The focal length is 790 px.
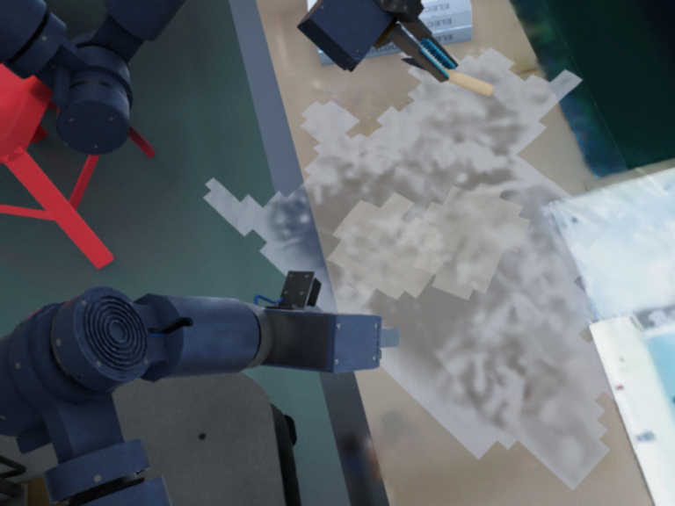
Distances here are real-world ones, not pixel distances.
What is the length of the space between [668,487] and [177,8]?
0.72 meters

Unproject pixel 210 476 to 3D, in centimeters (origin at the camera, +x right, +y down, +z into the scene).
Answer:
(-19.8, 34.8, 123.3)

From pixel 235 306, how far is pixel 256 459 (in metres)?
0.72

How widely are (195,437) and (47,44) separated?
2.262ft

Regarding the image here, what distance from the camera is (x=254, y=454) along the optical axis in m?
1.24

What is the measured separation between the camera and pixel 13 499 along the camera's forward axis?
3.963ft

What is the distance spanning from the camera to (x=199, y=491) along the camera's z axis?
48.23 inches

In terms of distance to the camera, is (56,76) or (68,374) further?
(56,76)

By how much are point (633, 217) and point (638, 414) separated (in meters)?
0.25

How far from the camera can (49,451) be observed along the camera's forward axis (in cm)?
129.3

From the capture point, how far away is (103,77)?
33.45 inches

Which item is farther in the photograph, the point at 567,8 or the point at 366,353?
the point at 567,8

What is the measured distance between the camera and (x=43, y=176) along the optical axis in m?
1.67

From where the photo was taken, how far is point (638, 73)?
1072mm

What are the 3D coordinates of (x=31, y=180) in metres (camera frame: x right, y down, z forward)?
(-0.643, -0.152, 1.660)

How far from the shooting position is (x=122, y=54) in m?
0.91

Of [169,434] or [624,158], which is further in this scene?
[169,434]

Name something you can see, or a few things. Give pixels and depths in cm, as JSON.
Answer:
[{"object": "small knife", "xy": [487, 90], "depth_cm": 91.6}, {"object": "white product box", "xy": [446, 37], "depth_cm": 112.6}]
